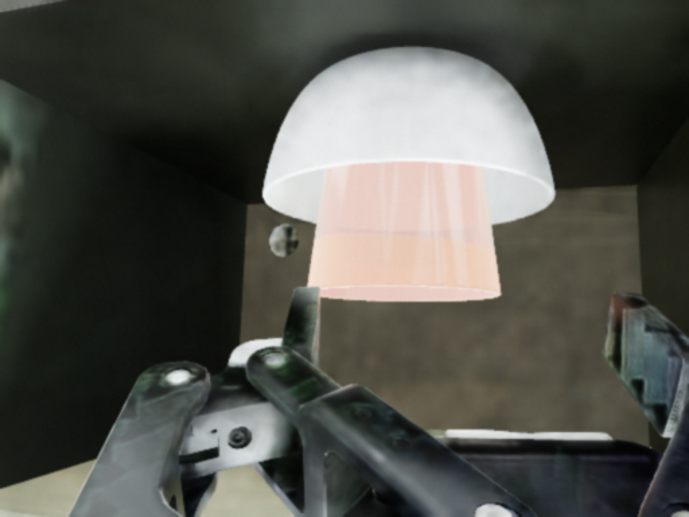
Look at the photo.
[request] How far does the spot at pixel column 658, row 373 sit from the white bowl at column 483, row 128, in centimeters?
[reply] 8.8
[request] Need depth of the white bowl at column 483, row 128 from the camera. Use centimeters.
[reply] 17.8
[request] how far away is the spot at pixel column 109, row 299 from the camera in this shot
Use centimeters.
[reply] 29.9
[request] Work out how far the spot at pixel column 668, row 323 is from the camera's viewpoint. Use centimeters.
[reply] 13.7
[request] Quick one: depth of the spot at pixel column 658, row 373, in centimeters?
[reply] 13.2
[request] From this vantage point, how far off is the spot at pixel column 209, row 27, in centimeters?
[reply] 19.3
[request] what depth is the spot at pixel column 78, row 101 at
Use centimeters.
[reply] 25.8
